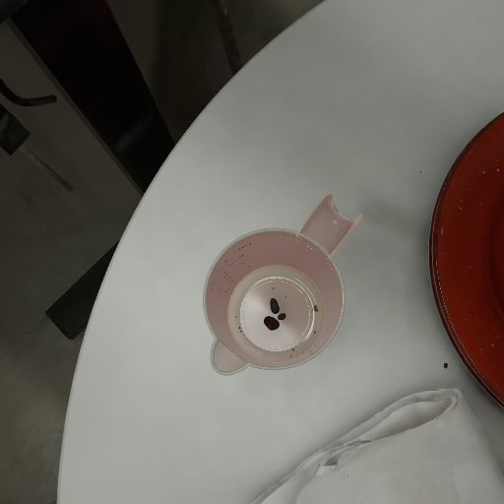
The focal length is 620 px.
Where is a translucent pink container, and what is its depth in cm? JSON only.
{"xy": [259, 288], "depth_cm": 44.8}
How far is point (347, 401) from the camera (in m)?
0.43
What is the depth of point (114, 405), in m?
0.44
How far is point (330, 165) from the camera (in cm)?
46.8
